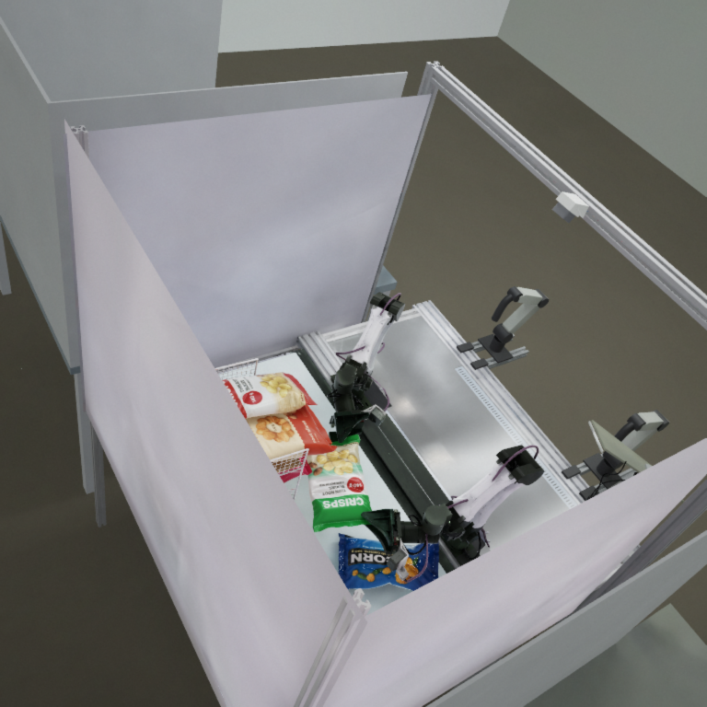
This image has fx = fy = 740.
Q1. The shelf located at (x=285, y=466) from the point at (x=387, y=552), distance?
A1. 1.3 ft

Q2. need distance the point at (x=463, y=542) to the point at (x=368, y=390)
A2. 2.1 ft

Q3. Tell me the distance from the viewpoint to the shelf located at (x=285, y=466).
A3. 5.8 ft

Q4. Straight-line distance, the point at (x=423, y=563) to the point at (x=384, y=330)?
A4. 2.4 ft

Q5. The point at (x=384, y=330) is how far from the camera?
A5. 7.7 ft

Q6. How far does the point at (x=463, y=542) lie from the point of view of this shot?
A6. 7.1 ft

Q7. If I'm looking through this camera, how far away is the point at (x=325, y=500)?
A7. 6.5 ft

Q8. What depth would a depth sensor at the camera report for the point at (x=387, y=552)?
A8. 6.4 ft

